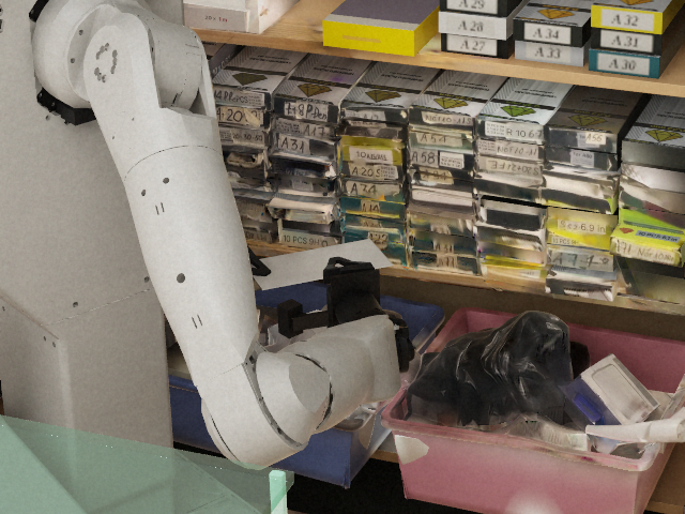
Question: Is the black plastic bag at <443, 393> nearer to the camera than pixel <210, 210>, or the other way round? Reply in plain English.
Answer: Of pixel <210, 210> and the black plastic bag at <443, 393>, the lower depth value goes to pixel <210, 210>.

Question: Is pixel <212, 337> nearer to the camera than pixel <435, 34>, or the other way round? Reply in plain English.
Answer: Of pixel <435, 34> and pixel <212, 337>, the lower depth value goes to pixel <212, 337>.

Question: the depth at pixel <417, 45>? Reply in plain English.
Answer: The picture puts pixel <417, 45> at a depth of 9.6ft.

